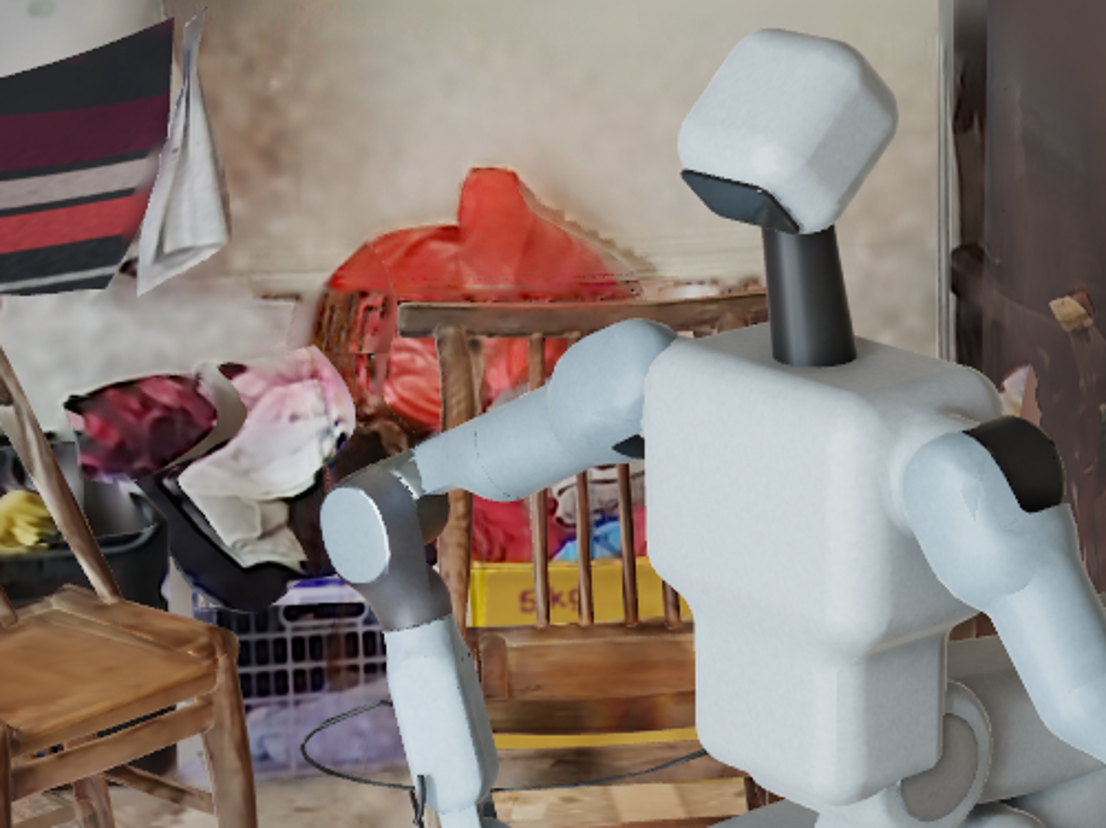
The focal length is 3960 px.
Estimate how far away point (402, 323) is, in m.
4.280
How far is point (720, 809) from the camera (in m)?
4.584
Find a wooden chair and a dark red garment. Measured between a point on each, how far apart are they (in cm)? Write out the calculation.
Wooden chair: pixel (12, 692), depth ≈ 410.1 cm
Dark red garment: pixel (177, 407), depth ≈ 489.6 cm
Offset in the image plane ≈ 34.8 cm
Depth offset = 489.6 − 410.1 = 79.5 cm
Straight-line distance = √(offset in the image plane² + depth offset²) = √(34.8² + 79.5²) = 86.8 cm
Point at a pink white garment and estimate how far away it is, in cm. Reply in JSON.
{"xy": [288, 420], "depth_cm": 472.2}
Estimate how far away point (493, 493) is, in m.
3.708
